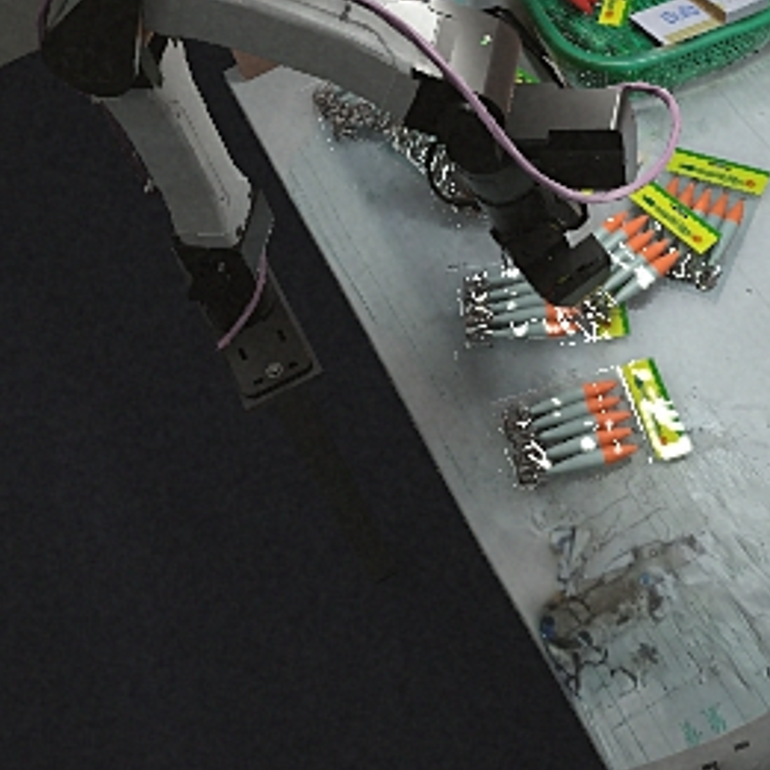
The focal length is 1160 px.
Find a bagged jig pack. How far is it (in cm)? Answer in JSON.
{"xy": [535, 426], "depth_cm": 101.3}
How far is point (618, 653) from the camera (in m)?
0.929
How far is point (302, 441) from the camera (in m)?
1.326
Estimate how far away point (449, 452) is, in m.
1.036
